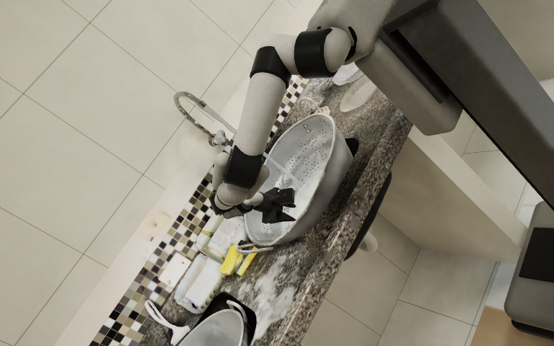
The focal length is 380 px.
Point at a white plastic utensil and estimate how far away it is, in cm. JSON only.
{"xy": [180, 333], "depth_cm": 132.5}
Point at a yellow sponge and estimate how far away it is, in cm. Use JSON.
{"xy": [229, 263], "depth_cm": 126.1}
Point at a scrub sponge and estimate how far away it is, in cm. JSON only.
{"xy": [240, 270], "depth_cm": 126.4}
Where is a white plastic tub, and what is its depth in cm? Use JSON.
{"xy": [203, 282], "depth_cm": 130.0}
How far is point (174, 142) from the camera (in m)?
1.433
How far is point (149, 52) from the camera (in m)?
1.406
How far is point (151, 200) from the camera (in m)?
1.386
